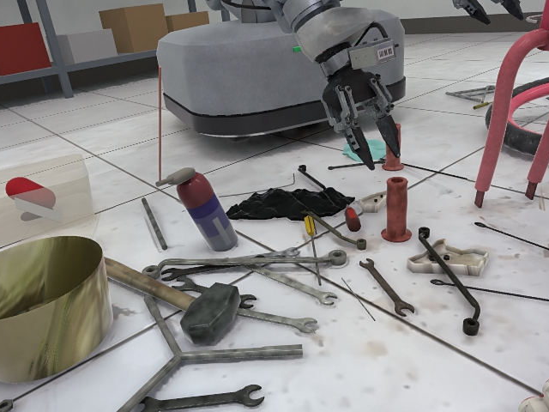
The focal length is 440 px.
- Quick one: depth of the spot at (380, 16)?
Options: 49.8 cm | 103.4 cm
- 103.4 cm
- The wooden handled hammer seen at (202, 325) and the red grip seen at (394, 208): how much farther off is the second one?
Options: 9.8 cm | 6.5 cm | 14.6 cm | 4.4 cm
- 14.6 cm
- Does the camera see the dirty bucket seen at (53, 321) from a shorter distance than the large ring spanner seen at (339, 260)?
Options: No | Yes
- Yes
